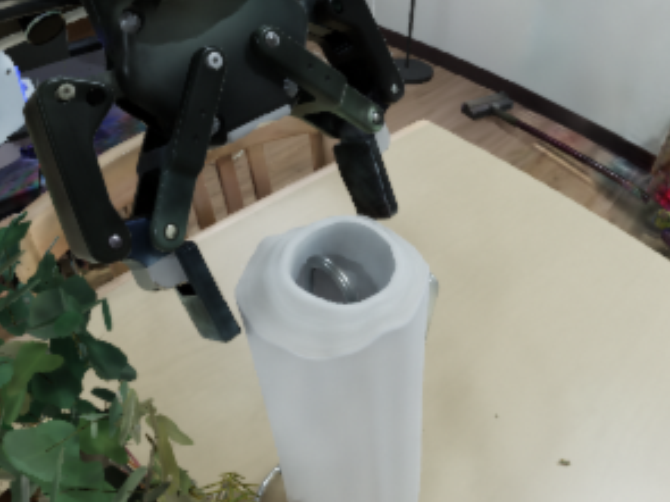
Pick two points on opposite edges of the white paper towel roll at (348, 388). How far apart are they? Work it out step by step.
True span ≈ 7.0 cm
Edges: (261, 388), (422, 388)
Span in the image = 422 - 261 = 161 px
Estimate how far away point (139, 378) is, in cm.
50.5
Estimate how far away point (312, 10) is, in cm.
21.0
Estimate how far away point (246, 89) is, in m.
0.184
